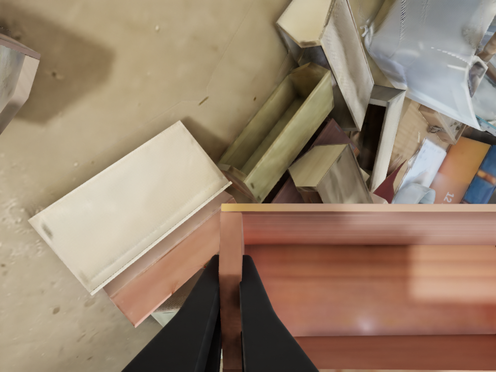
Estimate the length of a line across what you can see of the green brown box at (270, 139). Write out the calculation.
True span ≈ 12.7 cm
Edge pixels: (234, 187), (325, 68)
Apparent span = √((325 - 234)² + (187 - 68)²) = 150 px
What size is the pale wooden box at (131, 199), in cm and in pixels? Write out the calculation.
True span ≈ 12.1 cm
Edge pixels: (59, 258), (200, 145)
Apparent span = √((200 - 59)² + (258 - 145)²) = 181 px
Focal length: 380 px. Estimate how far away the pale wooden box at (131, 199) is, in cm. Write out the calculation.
Depth = focal length · true span / apparent span = 380 · 12.1 / 181 = 25.4 cm
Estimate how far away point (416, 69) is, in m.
0.40
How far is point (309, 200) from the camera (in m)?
0.38
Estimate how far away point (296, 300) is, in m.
0.16
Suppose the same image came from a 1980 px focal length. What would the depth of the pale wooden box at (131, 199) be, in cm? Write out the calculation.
Depth = focal length · true span / apparent span = 1980 · 12.1 / 181 = 132.4 cm
